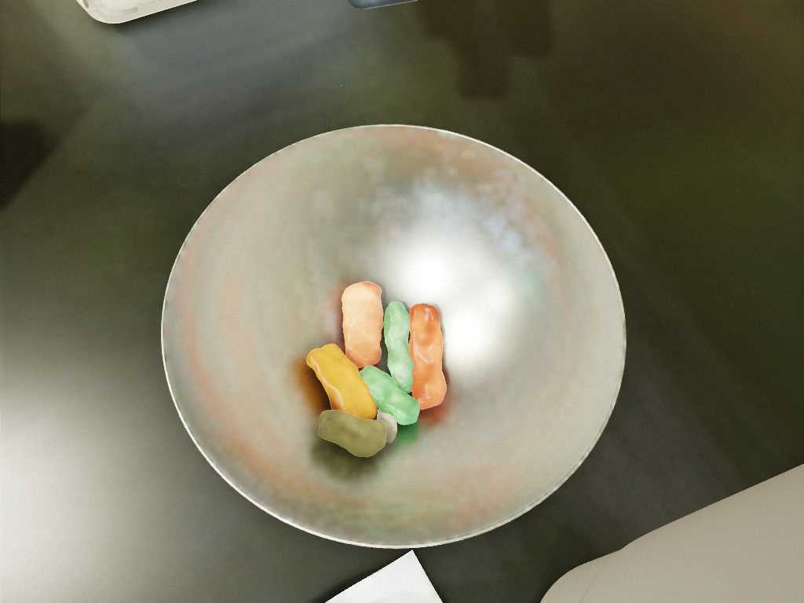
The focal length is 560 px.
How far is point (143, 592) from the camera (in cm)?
16.5
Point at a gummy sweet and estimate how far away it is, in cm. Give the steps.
Pixel: (421, 338)
Edges: (424, 303), (430, 407)
Apparent span = sqrt((430 - 424)^2 + (407 - 303)^2) = 104 px
Actual span: about 3.7 cm
Distance from the camera = focal length * actual span / apparent span = 560 * 3.7 / 104 = 19.9 cm
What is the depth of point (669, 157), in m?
0.248
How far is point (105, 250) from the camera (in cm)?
21.5
